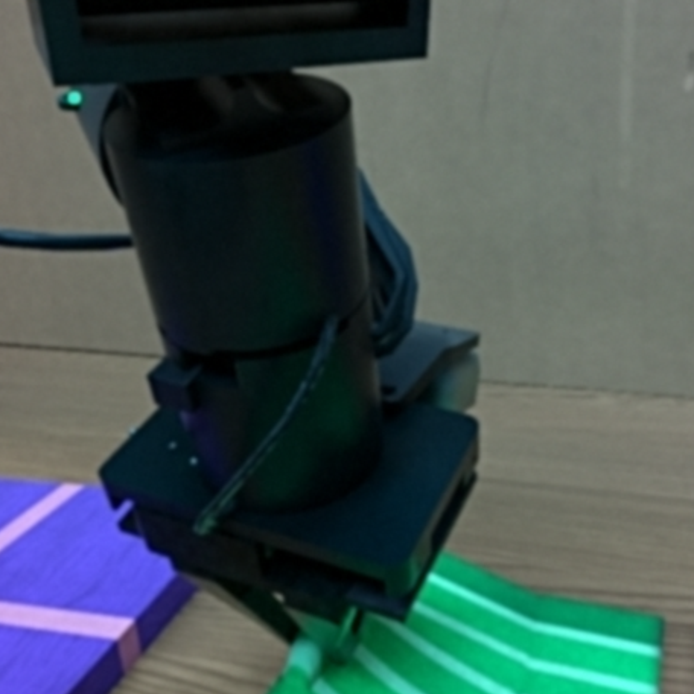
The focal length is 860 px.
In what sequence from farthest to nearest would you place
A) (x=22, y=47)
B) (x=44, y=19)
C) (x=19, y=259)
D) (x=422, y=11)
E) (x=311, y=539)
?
(x=19, y=259), (x=22, y=47), (x=311, y=539), (x=422, y=11), (x=44, y=19)

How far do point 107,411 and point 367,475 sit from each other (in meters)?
0.501

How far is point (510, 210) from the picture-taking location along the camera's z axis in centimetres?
64.2

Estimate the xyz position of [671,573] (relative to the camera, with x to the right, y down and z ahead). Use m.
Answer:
(0.162, 0.113, 0.416)

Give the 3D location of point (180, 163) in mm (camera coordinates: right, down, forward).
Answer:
(-34, -37, 181)

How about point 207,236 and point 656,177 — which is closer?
point 207,236

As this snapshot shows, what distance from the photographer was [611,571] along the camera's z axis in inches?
16.64

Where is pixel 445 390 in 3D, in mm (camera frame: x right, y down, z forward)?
(34, 15, 300)

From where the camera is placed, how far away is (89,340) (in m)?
0.865

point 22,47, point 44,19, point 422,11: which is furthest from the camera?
point 22,47

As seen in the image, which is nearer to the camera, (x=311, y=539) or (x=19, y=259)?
(x=311, y=539)

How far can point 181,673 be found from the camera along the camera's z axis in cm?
38.0

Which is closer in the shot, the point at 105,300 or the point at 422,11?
the point at 422,11

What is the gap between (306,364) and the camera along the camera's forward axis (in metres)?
0.212

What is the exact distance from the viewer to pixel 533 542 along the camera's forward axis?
456 millimetres

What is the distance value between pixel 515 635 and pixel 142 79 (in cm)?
28.5

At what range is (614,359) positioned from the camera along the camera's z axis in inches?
25.28

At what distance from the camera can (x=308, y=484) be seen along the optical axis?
0.233m

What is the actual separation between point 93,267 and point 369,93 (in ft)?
1.079

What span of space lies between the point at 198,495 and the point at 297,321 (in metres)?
0.073

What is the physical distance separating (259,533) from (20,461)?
1.444ft

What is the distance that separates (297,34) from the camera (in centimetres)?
18.2

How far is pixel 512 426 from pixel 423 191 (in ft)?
0.643
